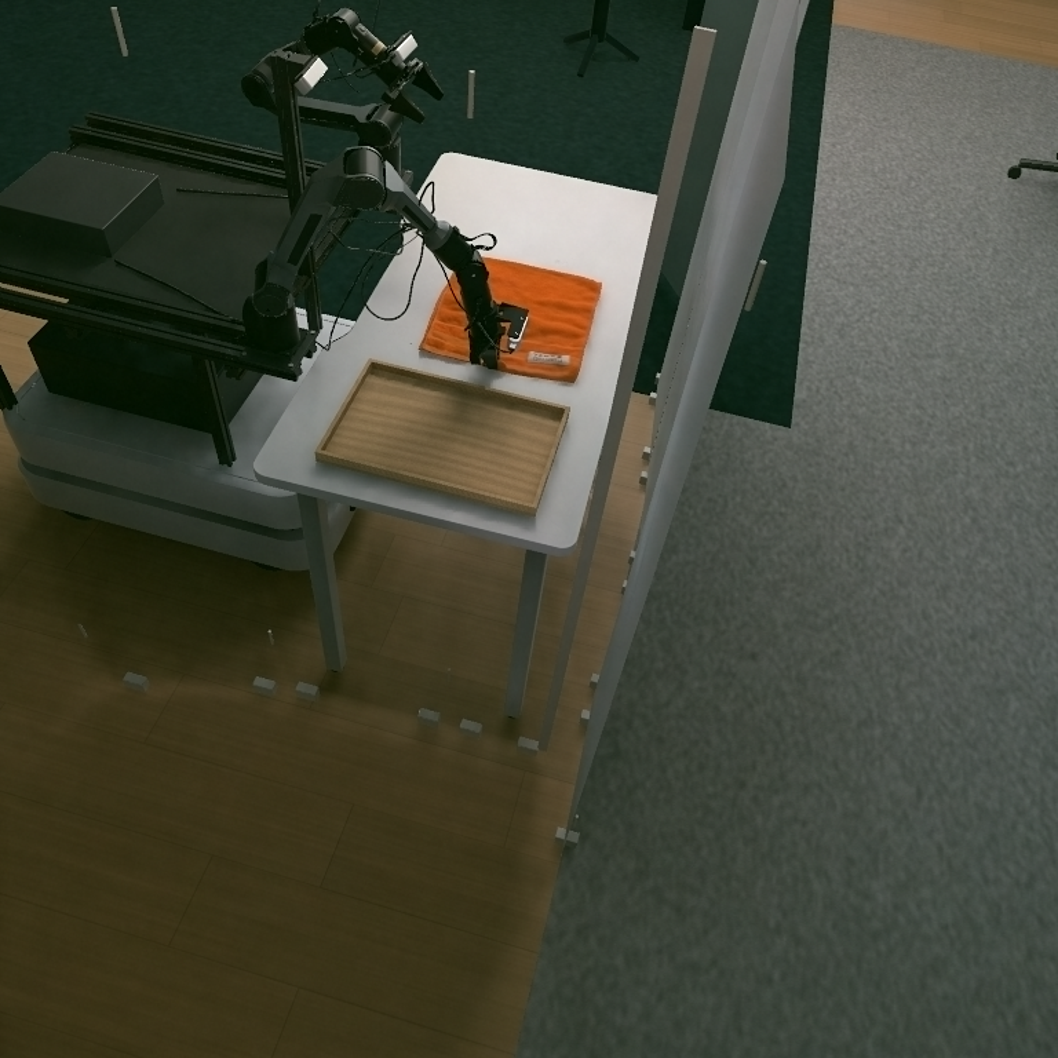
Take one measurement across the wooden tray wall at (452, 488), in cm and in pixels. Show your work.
True size ≈ 40.0 cm
Edges: (315, 453), (531, 508)
Size in the image = √((531 − 315)² + (508 − 453)²) = 223 px
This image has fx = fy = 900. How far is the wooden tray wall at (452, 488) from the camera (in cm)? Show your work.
Distance = focal length × true size ÷ size in the image = 900 × 40.0 ÷ 223 = 161.4 cm
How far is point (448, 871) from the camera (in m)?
1.93
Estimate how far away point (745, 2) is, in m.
2.55
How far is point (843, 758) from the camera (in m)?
2.17
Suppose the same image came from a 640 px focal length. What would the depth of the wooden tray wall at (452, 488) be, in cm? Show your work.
Distance = focal length × true size ÷ size in the image = 640 × 40.0 ÷ 223 = 114.8 cm
